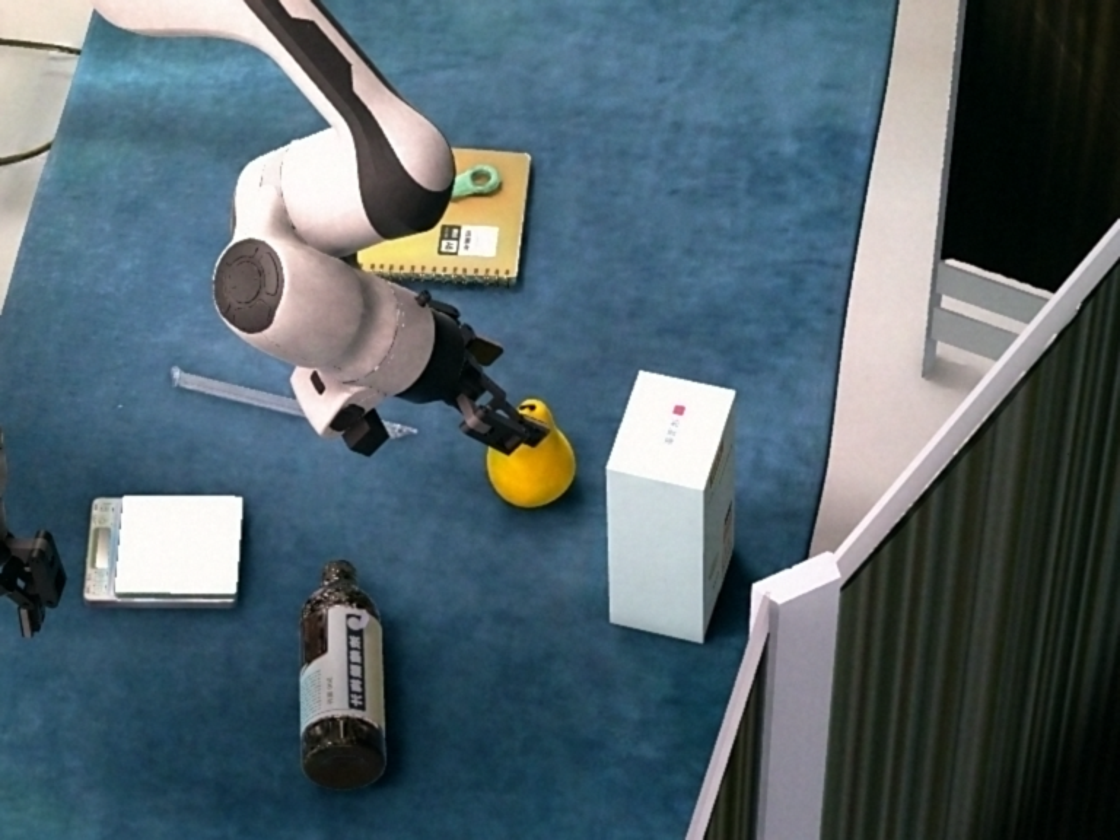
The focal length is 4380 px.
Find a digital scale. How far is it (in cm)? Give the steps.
Location: (145, 556)
Endpoints: (87, 551), (240, 551)
Apparent size = 240 − 87 = 153 px
Actual size ≈ 12.6 cm
Depth = focal length × actual size ÷ apparent size = 4380 × 12.6 ÷ 153 = 360.7 cm
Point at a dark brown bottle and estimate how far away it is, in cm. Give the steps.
Location: (353, 646)
Endpoints: (300, 675), (383, 674)
Apparent size = √((383 − 300)² + (675 − 674)²) = 83 px
Actual size ≈ 6.5 cm
Depth = focal length × actual size ÷ apparent size = 4380 × 6.5 ÷ 83 = 343.0 cm
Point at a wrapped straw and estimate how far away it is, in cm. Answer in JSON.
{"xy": [266, 403], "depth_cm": 368.2}
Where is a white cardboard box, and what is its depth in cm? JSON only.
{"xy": [680, 464], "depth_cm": 338.6}
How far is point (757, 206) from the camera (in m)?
3.828
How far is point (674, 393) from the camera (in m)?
3.429
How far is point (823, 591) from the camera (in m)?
2.312
